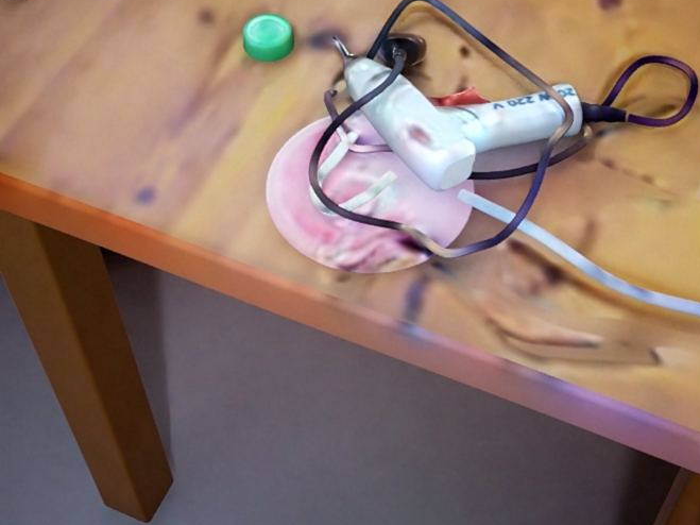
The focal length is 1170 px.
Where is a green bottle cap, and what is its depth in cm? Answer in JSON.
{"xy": [278, 44], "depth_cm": 68.9}
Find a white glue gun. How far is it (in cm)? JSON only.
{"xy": [437, 157], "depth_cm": 61.2}
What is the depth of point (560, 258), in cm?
61.4
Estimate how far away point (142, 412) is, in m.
1.144
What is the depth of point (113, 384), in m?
1.055
